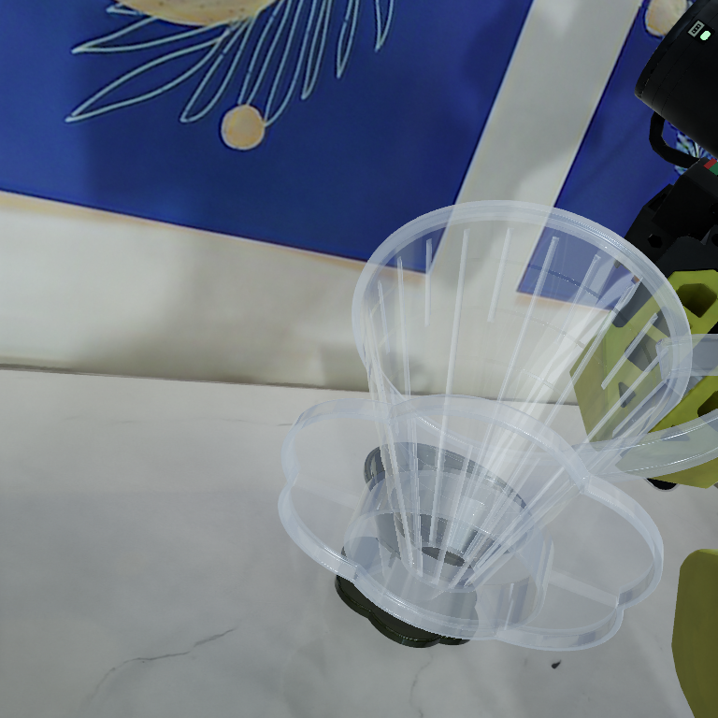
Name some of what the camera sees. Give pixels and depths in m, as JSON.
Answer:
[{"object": "clear dripper", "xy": [466, 378], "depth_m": 0.183}]

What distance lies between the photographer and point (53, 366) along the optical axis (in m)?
0.599

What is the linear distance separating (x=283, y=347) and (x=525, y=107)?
326mm

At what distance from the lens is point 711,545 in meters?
0.683

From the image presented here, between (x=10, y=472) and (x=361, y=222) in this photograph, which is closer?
(x=10, y=472)

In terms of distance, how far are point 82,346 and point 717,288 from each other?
509mm

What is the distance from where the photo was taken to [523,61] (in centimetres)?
66.8

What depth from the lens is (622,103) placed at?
0.747 meters

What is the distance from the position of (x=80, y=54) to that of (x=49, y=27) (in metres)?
0.025

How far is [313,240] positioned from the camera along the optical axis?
0.656m

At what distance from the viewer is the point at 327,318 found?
70.3 cm

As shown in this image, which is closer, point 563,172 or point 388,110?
point 388,110

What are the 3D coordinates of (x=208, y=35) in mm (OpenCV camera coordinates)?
(-111, -238, 535)

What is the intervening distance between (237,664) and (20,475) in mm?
190

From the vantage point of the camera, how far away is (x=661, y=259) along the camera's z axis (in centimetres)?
22.9

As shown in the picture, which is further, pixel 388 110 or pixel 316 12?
pixel 388 110

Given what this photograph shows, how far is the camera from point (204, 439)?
56.4 centimetres

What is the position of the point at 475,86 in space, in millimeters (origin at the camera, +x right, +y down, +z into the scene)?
(106, -247, 658)
